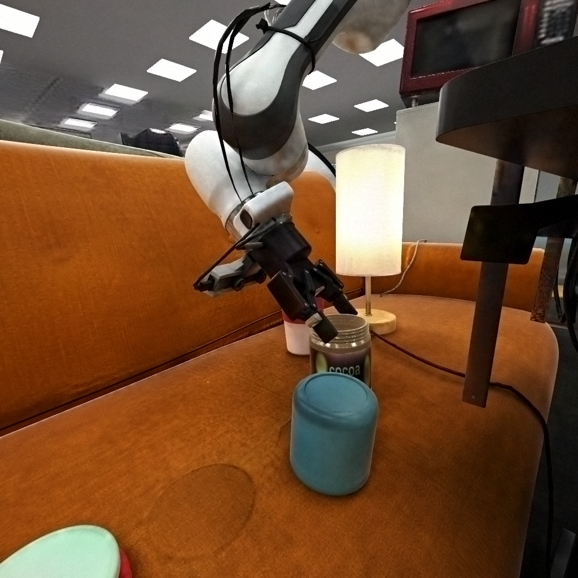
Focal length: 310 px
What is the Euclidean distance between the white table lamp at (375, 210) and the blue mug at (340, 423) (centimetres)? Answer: 44.3
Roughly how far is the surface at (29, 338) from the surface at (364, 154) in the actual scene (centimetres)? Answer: 63.9
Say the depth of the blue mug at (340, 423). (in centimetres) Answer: 26.2
